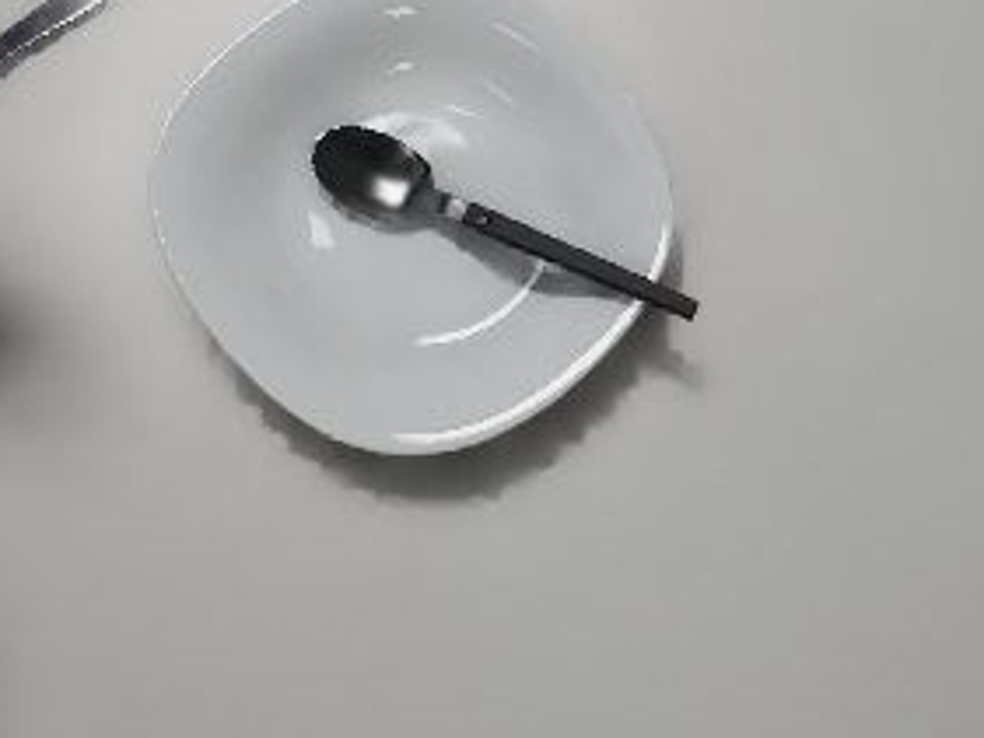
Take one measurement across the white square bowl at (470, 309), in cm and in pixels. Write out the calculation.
Actual size ~ 20.9 cm
Edges: (245, 370), (577, 38)
Size in pixels = sqrt((577 - 245)**2 + (370 - 38)**2) = 470 px
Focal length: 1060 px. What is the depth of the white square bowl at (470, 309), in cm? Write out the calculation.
Depth = focal length * actual size / size in pixels = 1060 * 20.9 / 470 = 47.1 cm
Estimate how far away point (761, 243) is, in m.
0.528
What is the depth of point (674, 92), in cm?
53.7
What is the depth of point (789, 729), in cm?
48.4
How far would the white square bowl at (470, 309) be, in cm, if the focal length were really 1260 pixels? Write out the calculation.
Depth = focal length * actual size / size in pixels = 1260 * 20.9 / 470 = 56.0 cm
